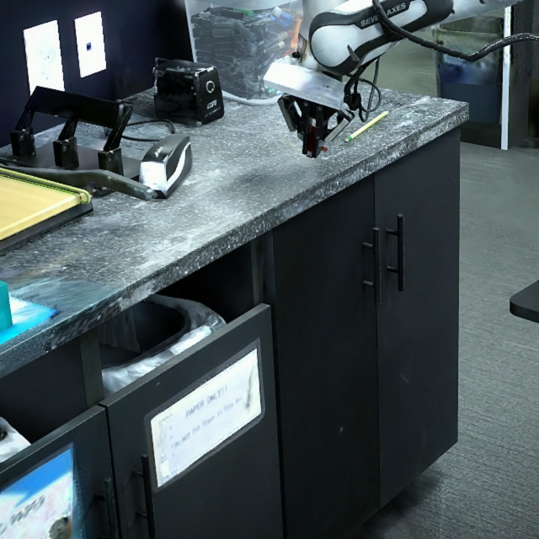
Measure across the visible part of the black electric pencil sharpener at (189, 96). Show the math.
Physical size ≈ 12.7 cm
Opposite edges: (189, 61), (189, 125)
Apparent size = 125 − 61 = 64 px
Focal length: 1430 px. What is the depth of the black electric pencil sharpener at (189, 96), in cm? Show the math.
Depth = focal length × physical size / apparent size = 1430 × 12.7 / 64 = 283.8 cm
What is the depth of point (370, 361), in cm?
270.2
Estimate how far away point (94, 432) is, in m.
2.105
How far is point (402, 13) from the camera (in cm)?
206.0
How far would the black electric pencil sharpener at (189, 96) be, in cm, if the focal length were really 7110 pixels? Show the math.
Depth = focal length × physical size / apparent size = 7110 × 12.7 / 64 = 1410.9 cm
